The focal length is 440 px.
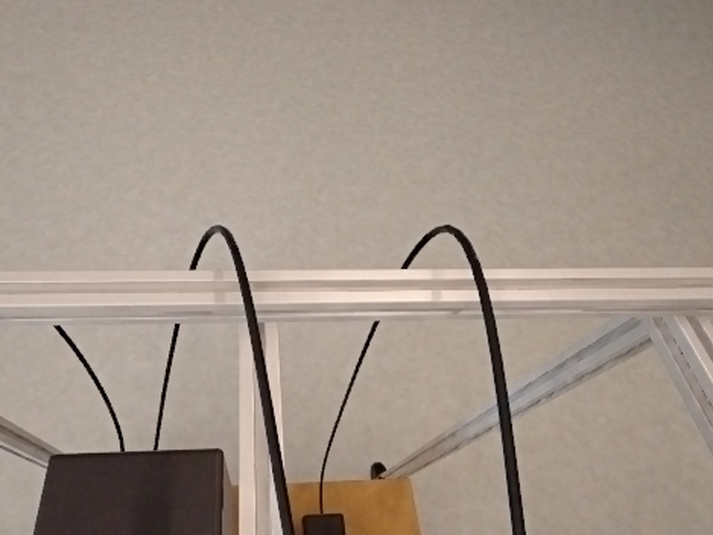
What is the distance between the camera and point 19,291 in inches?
7.22

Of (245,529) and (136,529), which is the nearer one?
(245,529)

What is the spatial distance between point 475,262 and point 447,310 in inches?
1.69

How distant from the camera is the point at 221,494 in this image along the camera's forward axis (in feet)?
1.19

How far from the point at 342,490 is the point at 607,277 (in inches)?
21.77

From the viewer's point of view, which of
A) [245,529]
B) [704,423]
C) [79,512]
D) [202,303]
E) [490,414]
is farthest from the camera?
[490,414]

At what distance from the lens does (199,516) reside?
0.35 meters

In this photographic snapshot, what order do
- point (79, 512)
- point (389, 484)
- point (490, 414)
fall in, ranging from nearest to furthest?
1. point (79, 512)
2. point (490, 414)
3. point (389, 484)

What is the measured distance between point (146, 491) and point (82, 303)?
10.03 inches

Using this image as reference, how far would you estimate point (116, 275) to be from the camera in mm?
193

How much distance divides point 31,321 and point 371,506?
0.61 metres

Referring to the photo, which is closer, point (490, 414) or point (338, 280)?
point (338, 280)

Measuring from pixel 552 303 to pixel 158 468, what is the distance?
34.3cm

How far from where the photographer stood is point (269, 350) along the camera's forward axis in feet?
0.69

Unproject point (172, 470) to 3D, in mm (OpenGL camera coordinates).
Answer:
(-168, -186, -362)

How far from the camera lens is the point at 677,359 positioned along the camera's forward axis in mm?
277

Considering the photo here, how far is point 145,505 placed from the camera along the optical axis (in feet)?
1.12

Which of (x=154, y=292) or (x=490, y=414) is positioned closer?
(x=154, y=292)

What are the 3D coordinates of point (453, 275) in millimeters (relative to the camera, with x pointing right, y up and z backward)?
(47, -6, -235)

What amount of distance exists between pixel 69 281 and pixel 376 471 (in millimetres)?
746

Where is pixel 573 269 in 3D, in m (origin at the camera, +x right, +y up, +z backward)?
(0.110, -0.003, -0.253)

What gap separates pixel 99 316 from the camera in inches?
7.57

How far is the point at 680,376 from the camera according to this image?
0.27m
